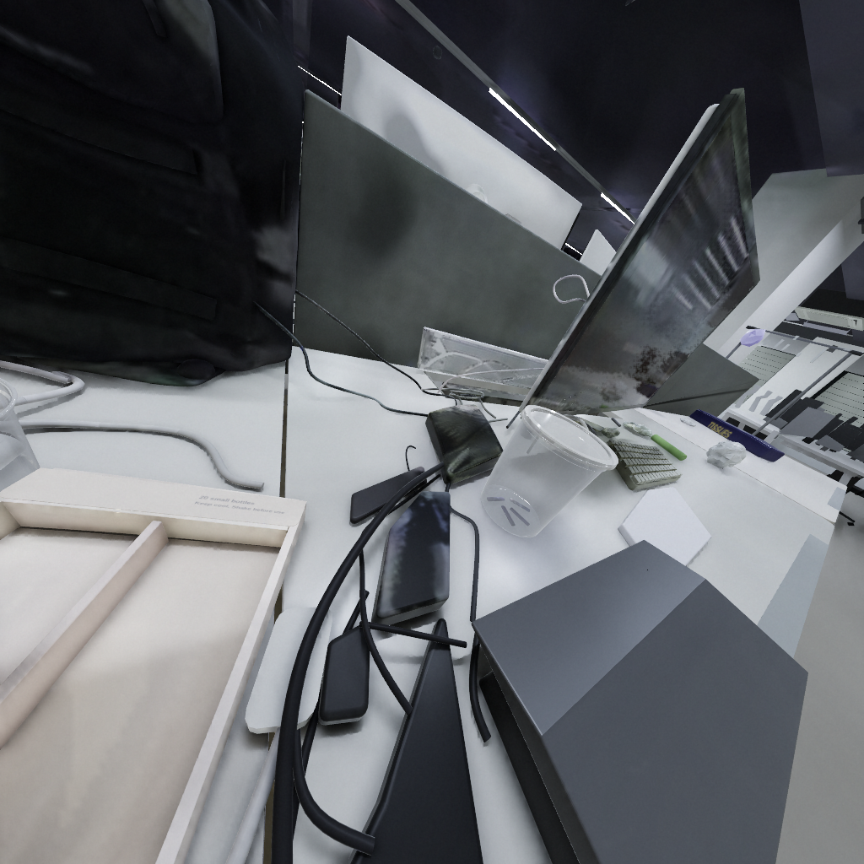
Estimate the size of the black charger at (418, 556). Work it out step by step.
Actual size ~ 12.6 cm
Endpoints: (407, 619), (431, 491)
Size in pixels = sqrt((431 - 407)**2 + (619 - 491)**2) = 130 px
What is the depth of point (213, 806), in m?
0.119
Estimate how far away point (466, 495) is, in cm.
35.2
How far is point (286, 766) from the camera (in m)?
0.122
